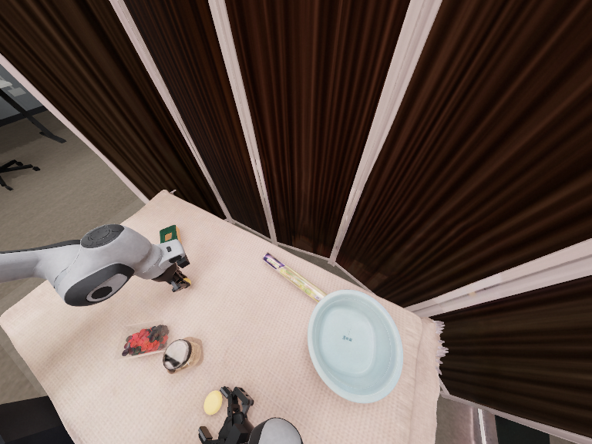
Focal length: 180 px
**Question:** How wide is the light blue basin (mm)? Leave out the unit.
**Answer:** 252

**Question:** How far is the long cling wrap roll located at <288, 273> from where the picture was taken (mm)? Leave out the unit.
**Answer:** 655

